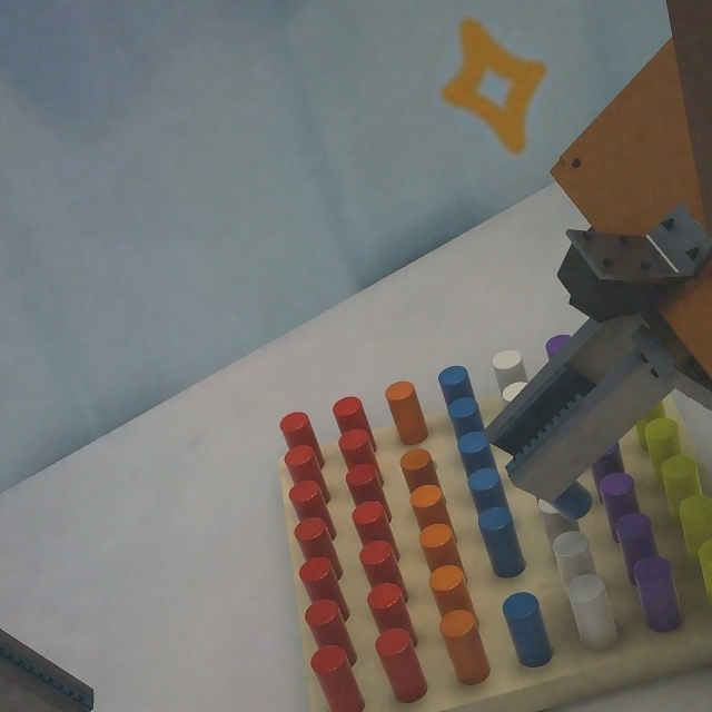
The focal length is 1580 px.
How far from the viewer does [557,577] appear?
663 millimetres

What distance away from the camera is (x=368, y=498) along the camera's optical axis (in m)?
0.71

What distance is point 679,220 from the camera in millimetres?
559

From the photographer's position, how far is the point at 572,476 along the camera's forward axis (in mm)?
594

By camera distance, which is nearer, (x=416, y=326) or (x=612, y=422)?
(x=612, y=422)

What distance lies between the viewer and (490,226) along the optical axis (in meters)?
0.93

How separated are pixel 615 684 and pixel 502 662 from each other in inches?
1.79

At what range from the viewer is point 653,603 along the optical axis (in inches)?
24.19

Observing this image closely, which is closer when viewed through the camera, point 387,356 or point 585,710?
point 585,710

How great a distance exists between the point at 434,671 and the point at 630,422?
5.40 inches

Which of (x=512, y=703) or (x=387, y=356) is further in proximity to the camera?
(x=387, y=356)

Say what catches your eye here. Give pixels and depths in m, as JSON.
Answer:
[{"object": "red peg", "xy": [403, 664], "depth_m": 0.618}, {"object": "blue peg", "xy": [493, 533], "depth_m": 0.656}, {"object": "orange peg", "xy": [404, 395], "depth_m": 0.744}, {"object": "purple peg", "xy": [655, 605], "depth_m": 0.615}]

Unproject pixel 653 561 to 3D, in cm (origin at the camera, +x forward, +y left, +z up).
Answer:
(61.6, -11.6, -8.0)

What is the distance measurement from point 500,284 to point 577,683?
304 millimetres

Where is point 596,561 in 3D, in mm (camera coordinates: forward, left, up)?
(664, -101, -86)

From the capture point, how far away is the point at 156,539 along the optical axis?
0.78 meters

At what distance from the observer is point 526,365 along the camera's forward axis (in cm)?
81.0

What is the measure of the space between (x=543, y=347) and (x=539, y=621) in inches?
9.08
